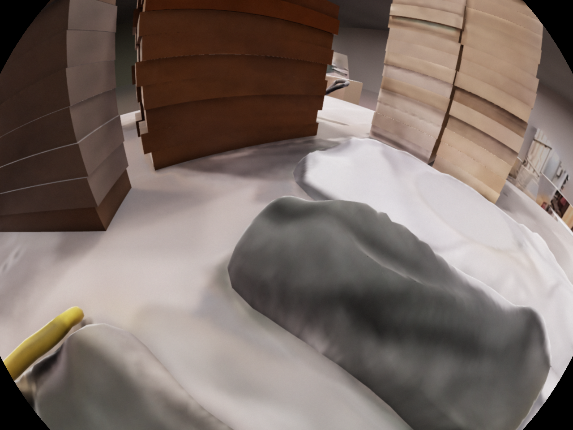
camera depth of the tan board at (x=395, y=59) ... 20 centimeters
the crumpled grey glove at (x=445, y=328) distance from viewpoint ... 5 centimeters
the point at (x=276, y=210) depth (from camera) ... 8 centimeters
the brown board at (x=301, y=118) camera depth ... 21 centimeters
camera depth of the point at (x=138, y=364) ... 4 centimeters
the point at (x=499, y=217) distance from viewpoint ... 14 centimeters
